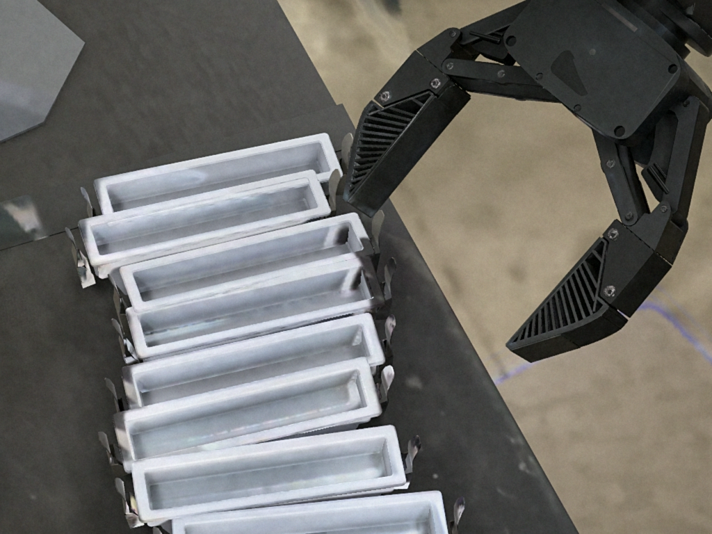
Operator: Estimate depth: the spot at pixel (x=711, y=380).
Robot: 2.50 m
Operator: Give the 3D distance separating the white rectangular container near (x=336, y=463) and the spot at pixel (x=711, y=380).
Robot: 1.31 m
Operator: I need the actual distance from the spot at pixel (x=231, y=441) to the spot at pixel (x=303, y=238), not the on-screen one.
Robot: 0.14 m
